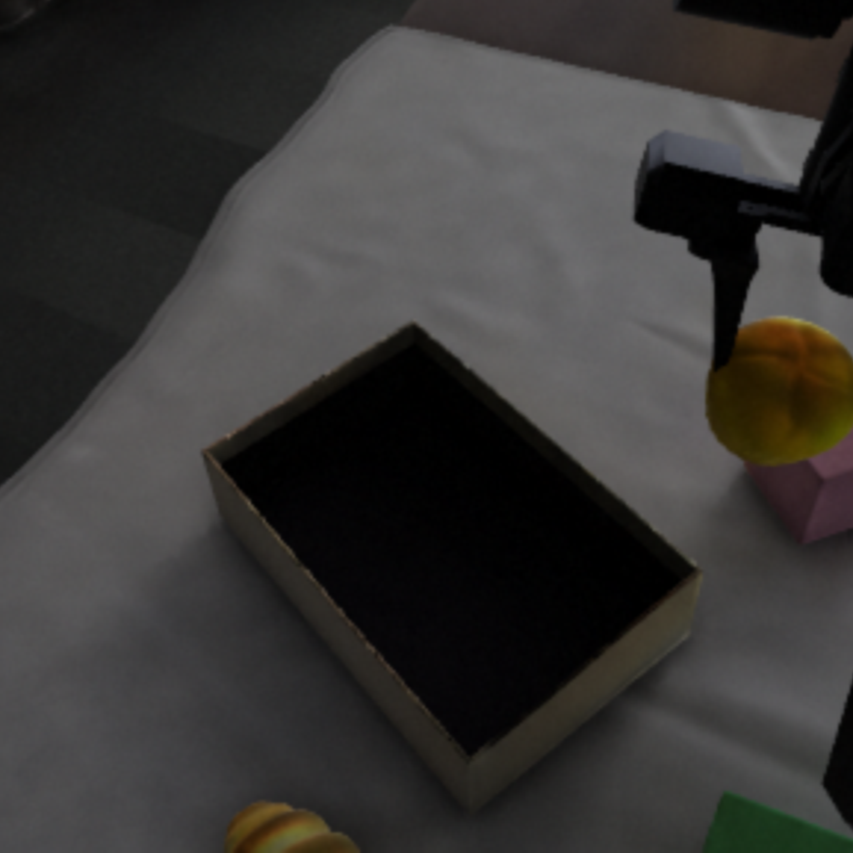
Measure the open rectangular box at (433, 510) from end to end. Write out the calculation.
Actual size ≈ 24.8 cm
Edge pixels: (321, 375), (598, 709)
Size in the image = √((598 - 321)² + (709 - 375)²) = 434 px
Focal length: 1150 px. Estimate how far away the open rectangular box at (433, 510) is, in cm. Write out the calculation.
Depth = focal length × actual size / size in the image = 1150 × 24.8 / 434 = 65.7 cm
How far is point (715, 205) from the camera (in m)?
0.475
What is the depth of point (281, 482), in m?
0.720
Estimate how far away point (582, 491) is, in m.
0.640
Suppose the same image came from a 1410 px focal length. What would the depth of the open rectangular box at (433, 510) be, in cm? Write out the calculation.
Depth = focal length × actual size / size in the image = 1410 × 24.8 / 434 = 80.6 cm
